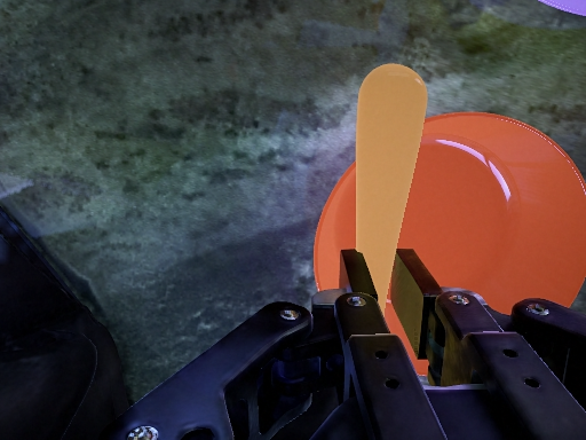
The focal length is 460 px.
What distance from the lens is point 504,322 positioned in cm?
12.3

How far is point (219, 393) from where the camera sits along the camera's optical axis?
8.9cm

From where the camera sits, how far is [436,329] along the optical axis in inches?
4.91

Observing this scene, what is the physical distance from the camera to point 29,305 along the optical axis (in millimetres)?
240

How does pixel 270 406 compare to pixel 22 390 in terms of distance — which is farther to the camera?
pixel 22 390

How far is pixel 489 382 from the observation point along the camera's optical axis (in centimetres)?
9.0

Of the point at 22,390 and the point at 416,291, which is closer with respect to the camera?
the point at 416,291

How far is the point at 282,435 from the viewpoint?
0.26 m

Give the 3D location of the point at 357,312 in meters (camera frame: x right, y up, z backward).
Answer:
(0.016, -0.023, -0.118)

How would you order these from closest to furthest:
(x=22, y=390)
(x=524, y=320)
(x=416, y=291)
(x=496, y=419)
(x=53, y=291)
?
1. (x=496, y=419)
2. (x=524, y=320)
3. (x=416, y=291)
4. (x=22, y=390)
5. (x=53, y=291)

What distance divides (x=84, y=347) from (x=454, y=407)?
0.20m

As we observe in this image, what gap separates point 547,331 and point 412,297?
0.04 m

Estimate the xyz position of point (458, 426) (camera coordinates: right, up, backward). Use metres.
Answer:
(0.030, -0.037, -0.083)

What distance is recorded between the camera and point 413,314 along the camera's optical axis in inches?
5.59

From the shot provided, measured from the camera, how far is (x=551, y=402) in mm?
80

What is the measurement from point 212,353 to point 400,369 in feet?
0.13

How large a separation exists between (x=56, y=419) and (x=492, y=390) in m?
0.19
